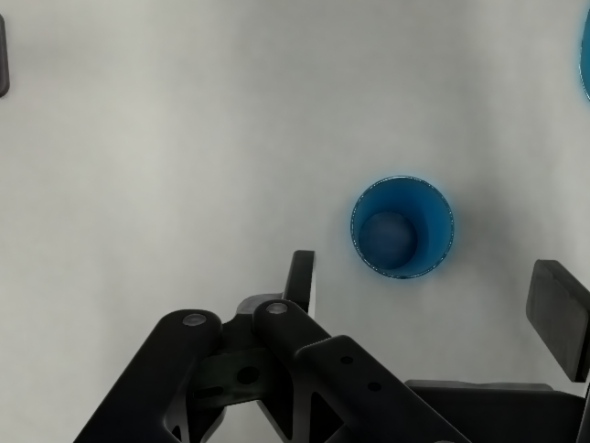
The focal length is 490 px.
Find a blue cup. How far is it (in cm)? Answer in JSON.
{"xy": [383, 234], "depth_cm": 24.4}
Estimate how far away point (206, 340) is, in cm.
10.6
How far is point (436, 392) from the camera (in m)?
0.095
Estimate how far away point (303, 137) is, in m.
0.252
